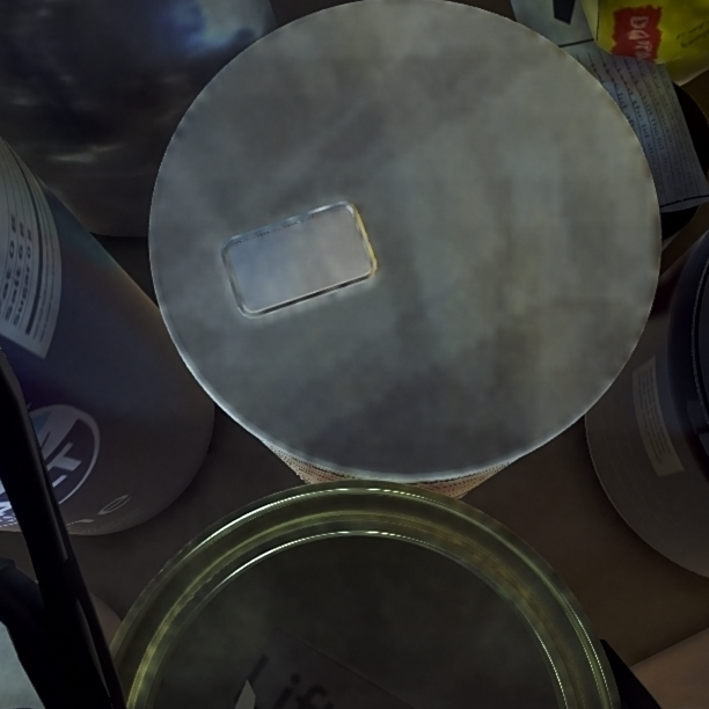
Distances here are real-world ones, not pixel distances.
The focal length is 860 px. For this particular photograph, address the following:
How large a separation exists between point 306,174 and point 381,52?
25 millimetres

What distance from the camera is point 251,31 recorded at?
7.83 inches

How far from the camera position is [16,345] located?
129mm

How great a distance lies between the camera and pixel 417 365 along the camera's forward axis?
133mm

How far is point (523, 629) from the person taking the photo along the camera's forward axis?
0.420 feet

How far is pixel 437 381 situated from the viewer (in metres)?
0.132

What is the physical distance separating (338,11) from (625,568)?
18.5cm

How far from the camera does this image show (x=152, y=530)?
0.263m

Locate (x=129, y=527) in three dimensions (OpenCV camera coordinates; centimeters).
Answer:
(-6.8, 5.3, 26.2)

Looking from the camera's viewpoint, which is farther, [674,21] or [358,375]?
[674,21]

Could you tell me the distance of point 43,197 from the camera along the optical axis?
14.4cm

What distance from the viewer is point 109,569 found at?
0.261 m

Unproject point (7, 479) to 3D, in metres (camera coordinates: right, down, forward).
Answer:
(-0.029, 0.010, 0.073)

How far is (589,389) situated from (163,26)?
4.68 inches

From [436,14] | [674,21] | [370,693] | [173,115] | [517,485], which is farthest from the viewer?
[517,485]

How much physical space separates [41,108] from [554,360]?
140mm

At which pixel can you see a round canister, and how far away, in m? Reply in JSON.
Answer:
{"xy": [338, 290], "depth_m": 0.135}
